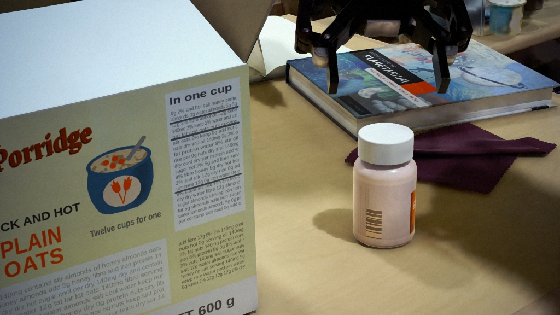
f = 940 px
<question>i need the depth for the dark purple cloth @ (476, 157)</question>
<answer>about 36.1 inches</answer>
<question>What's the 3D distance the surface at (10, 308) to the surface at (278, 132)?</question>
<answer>about 18.4 inches</answer>
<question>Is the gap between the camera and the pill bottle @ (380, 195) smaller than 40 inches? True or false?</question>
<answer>true</answer>
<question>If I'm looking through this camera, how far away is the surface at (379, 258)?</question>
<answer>about 29.4 inches</answer>
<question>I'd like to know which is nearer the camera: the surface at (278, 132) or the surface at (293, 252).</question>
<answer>the surface at (293, 252)</answer>
